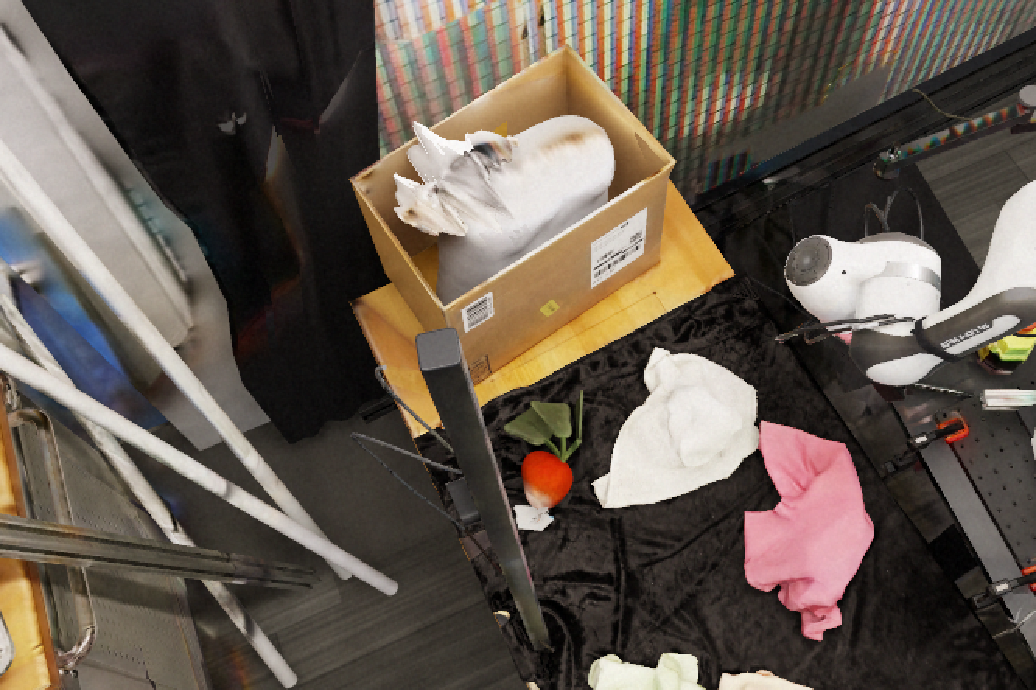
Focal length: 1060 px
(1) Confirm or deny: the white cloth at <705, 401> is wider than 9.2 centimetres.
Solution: yep
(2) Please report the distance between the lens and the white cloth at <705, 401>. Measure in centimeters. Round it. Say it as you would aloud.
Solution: one hundred fifty-four centimetres
